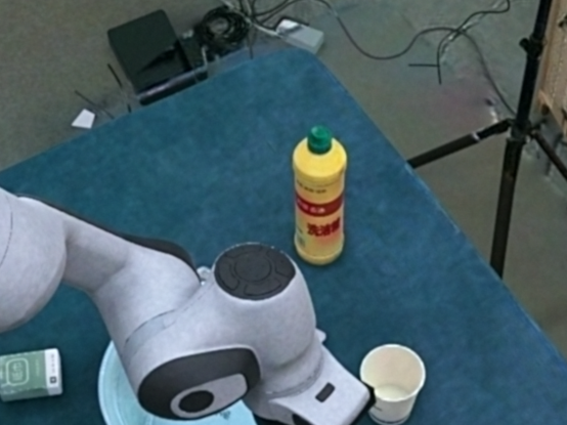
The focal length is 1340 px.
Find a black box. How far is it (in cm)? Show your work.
Location: (135, 46)
Opposite edges: (123, 71), (180, 43)
Size in the image = sqrt((180 - 123)^2 + (71 - 43)^2) = 64 px
Physical size ≈ 13.9 cm
Depth = focal length * physical size / size in the image = 1340 * 13.9 / 64 = 291.0 cm
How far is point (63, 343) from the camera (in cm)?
166.2
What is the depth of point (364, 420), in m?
1.611
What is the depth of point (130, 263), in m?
1.216
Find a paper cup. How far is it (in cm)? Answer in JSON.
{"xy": [393, 406], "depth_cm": 154.9}
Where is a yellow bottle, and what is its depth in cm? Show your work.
Location: (318, 236)
Opposite edges: (295, 201), (343, 201)
Size in the image = 343 - 295 = 48 px
Physical size ≈ 5.9 cm
Depth = focal length * physical size / size in the image = 1340 * 5.9 / 48 = 164.7 cm
